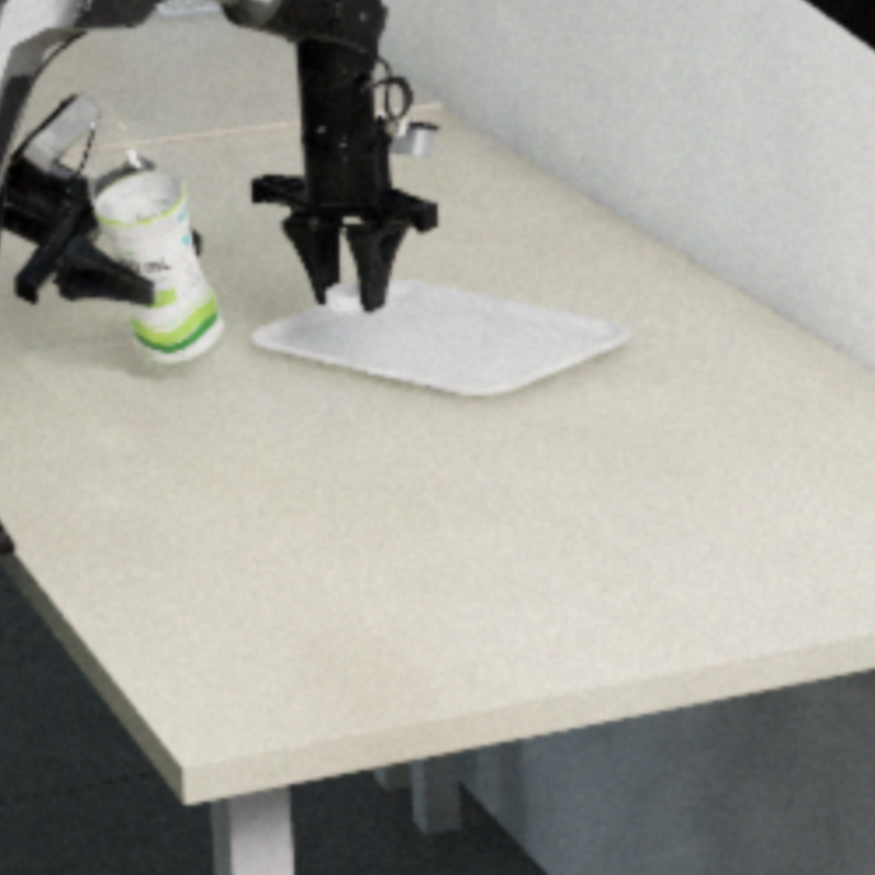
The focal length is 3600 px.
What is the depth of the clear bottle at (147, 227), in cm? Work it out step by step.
Physical size ≈ 22.3 cm
Opposite edges: (108, 98), (190, 367)
Size in the image = √((190 - 108)² + (367 - 98)²) = 281 px
Distance = focal length · physical size / size in the image = 3600 · 22.3 / 281 = 285.7 cm
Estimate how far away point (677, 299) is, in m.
2.977
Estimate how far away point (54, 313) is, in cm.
298.0
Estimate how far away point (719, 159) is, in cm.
300.3
